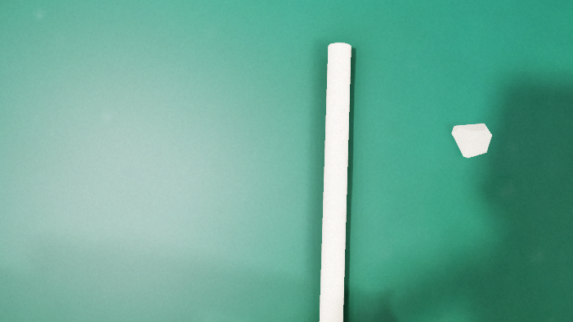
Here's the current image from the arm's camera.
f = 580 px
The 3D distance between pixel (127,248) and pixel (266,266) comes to 1.1 in.
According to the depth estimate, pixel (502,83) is 4.5 in from the camera.
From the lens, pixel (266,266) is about 4.6 in away.
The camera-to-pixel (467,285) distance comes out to 4.5 in.
